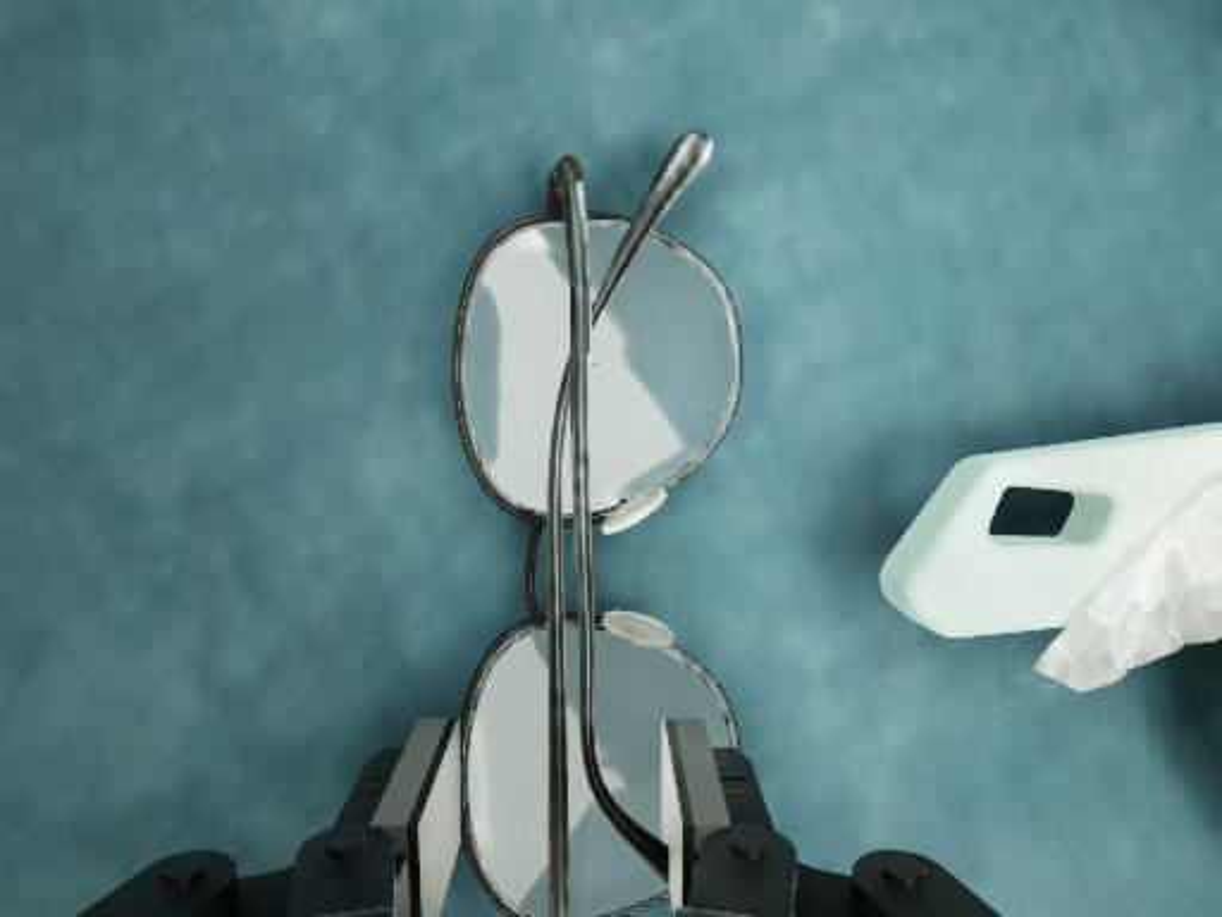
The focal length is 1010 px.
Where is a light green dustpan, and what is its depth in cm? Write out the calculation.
Location: (1134, 605)
Edge pixels: (1043, 447), (1076, 690)
Size in pixels = √((1076 − 1043)² + (690 − 447)²) = 245 px
Actual size ≈ 3.7 cm
Depth = focal length × actual size ÷ size in pixels = 1010 × 3.7 ÷ 245 = 15.3 cm
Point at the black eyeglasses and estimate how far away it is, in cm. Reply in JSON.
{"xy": [540, 753], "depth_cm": 17.6}
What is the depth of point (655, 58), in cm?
17.6
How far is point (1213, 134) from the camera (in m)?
0.184
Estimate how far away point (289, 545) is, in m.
0.174
